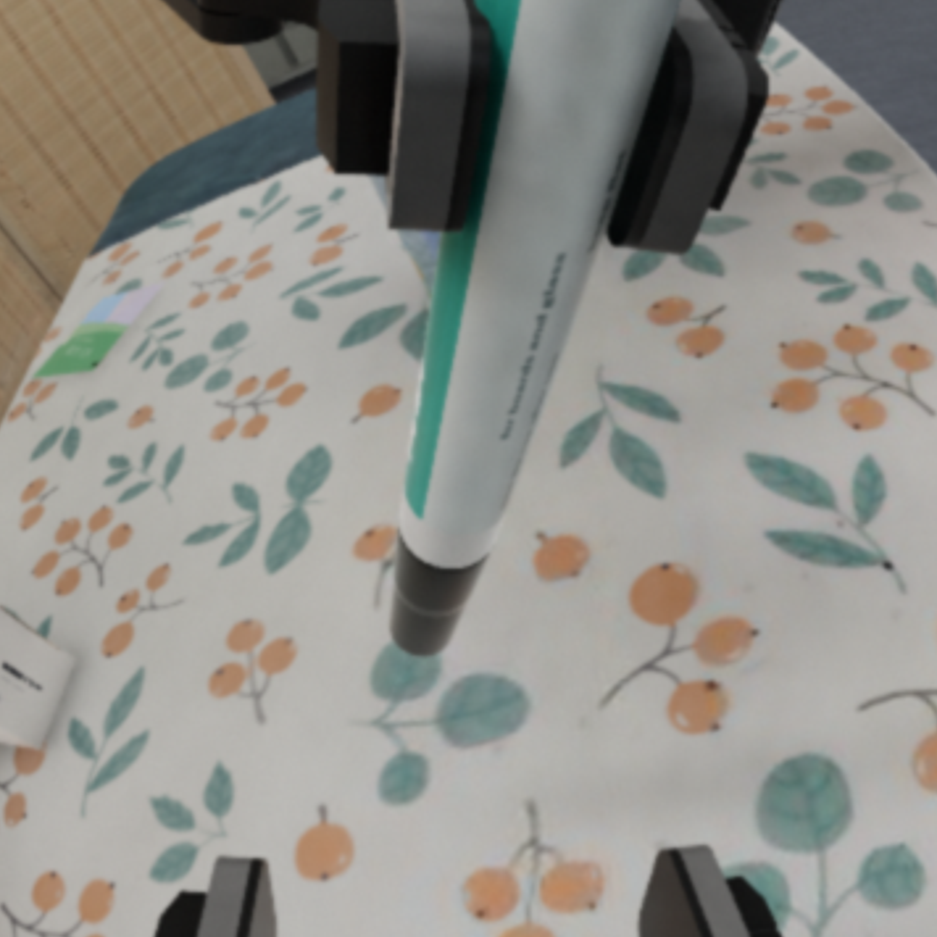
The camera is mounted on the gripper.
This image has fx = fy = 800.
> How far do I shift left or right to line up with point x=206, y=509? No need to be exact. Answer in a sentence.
In the left-right direction, point x=206, y=509 is displaced from the claw by 11 centimeters to the left.
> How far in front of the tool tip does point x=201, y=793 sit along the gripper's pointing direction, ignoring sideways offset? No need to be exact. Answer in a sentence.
Along the tool axis, point x=201, y=793 sits beyond the tool tip by 18 centimeters.
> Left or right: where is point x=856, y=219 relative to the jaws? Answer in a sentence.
From the hand's current position, point x=856, y=219 is to the right.
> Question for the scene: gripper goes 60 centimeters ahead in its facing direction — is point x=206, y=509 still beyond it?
No.
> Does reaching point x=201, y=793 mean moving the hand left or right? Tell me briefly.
To reach point x=201, y=793, the hand has to go left.
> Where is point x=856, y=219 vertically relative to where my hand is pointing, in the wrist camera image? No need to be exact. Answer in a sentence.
The gripper-frame vertical offset from the gripper line to point x=856, y=219 comes out to 10 centimeters up.
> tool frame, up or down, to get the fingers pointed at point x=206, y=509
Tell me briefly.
Move down.
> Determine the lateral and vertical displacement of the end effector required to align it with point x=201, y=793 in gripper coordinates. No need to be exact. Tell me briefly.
You'd move 9 centimeters to the left and 14 centimeters down.
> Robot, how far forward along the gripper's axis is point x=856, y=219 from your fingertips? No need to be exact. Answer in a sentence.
In the gripper's forward direction, the gap from the tips to point x=856, y=219 measures 33 centimeters.
